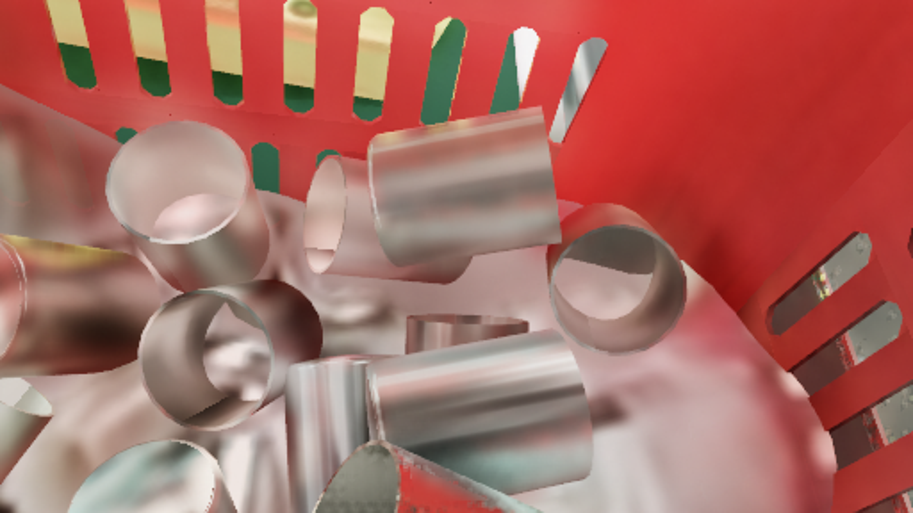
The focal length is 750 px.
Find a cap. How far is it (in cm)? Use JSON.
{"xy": [234, 253], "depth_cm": 14.7}
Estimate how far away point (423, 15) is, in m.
0.140
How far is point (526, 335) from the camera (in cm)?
12.4
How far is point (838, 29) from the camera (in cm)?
12.7
